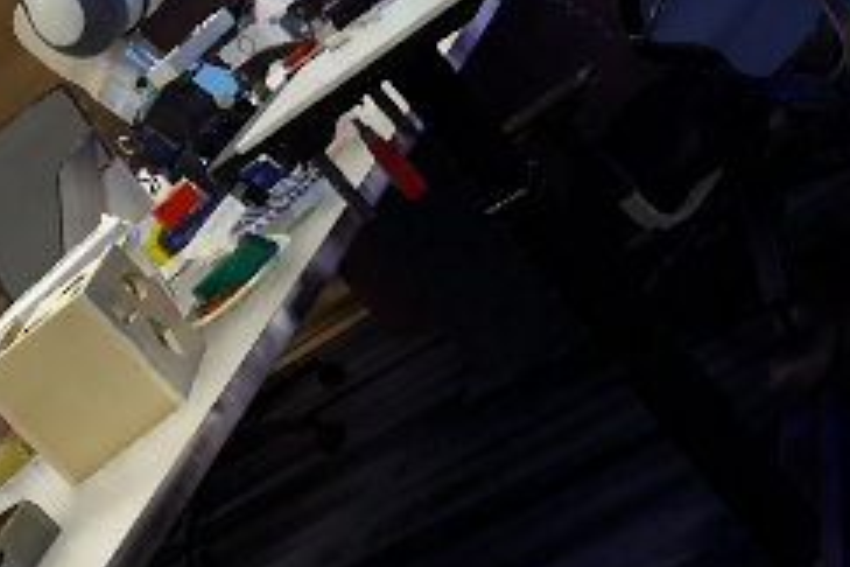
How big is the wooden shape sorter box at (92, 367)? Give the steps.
Physical size ≈ 19.0 cm
Edges: (14, 429), (173, 304)
Size in pixels = √((173 − 14)² + (429 − 304)²) = 202 px
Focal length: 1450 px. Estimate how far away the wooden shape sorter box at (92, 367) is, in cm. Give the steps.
Depth = focal length × physical size ÷ size in pixels = 1450 × 19.0 ÷ 202 = 136.4 cm
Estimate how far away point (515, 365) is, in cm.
293.9
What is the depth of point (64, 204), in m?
2.116
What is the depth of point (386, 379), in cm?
342.7
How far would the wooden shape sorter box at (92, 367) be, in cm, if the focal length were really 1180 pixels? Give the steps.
Depth = focal length × physical size ÷ size in pixels = 1180 × 19.0 ÷ 202 = 111.0 cm
